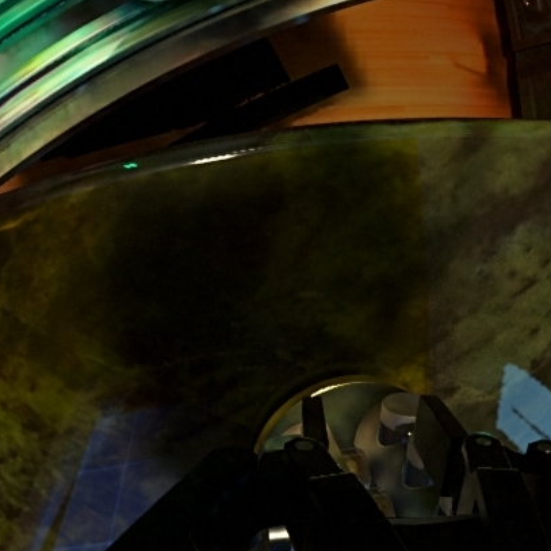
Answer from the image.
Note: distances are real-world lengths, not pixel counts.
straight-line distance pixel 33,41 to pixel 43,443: 362 millimeters.
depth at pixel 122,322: 369 millimeters.
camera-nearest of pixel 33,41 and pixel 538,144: Pixel 33,41.
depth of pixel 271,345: 392 millimeters.
